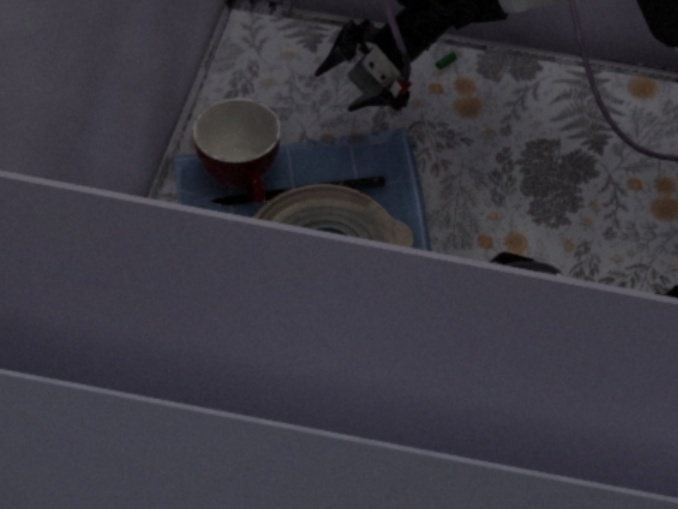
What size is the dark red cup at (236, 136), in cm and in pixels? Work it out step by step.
True size ≈ 11.8 cm
Opposite edges: (222, 186), (247, 99)
Size in pixels = √((247 - 222)² + (186 - 99)²) = 91 px
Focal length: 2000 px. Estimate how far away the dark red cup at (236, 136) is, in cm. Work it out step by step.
Distance = focal length · true size / size in pixels = 2000 · 11.8 / 91 = 259.3 cm
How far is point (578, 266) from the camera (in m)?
2.503
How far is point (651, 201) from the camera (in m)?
2.571
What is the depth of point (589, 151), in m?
2.626
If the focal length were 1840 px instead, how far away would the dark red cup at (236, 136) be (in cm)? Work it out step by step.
Distance = focal length · true size / size in pixels = 1840 · 11.8 / 91 = 238.6 cm
